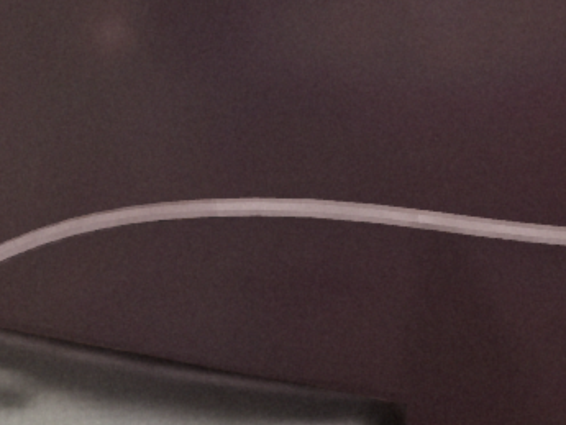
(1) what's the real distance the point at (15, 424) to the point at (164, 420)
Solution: 24mm
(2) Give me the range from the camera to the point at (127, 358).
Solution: 251mm
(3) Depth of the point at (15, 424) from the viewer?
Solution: 240mm
